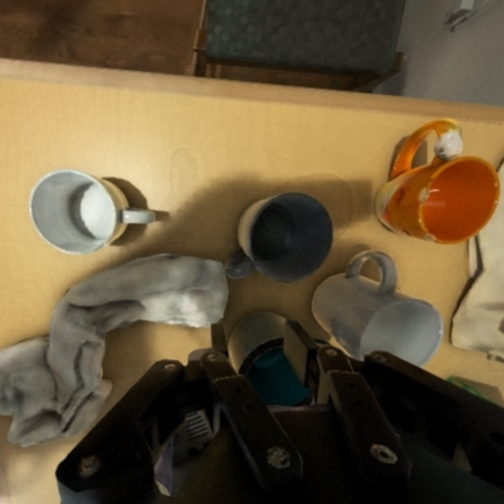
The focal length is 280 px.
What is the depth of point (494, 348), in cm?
40.6
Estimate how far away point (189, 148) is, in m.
0.327
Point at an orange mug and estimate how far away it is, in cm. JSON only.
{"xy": [428, 213], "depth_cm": 35.0}
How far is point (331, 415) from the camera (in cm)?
9.0
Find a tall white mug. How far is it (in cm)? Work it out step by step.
Position in the image: (354, 321)
Edges: (345, 349), (406, 294)
Size in pixels = √((406 − 345)² + (349 − 294)²) = 82 px
Real size ≈ 8.3 cm
Distance from the camera = focal length × real size ÷ size in pixels = 280 × 8.3 ÷ 82 = 28.3 cm
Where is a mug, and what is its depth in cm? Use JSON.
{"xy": [92, 205], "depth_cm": 32.9}
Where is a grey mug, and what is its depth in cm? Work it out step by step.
Position in the image: (305, 230)
Edges: (238, 233), (332, 241)
Size in pixels = √((332 − 238)² + (241 − 233)²) = 94 px
Real size ≈ 10.6 cm
Distance from the camera = focal length × real size ÷ size in pixels = 280 × 10.6 ÷ 94 = 31.6 cm
